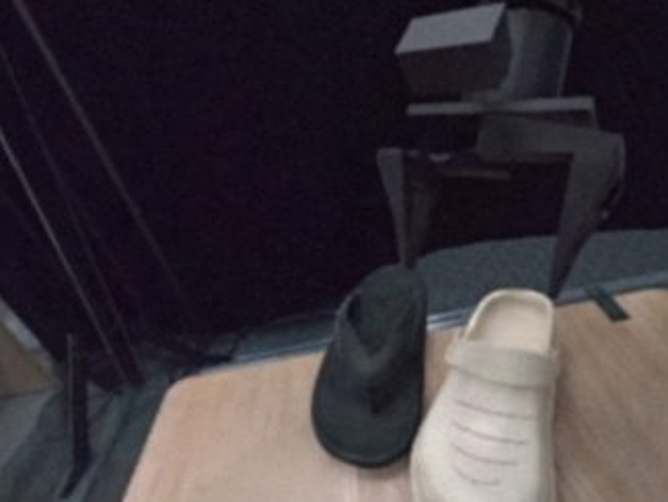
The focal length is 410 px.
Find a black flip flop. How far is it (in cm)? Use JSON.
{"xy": [387, 346], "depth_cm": 39.3}
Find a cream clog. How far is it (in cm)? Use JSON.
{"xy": [481, 480], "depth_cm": 27.3}
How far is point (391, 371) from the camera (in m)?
0.38
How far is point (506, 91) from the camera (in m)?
0.23
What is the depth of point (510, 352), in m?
0.30
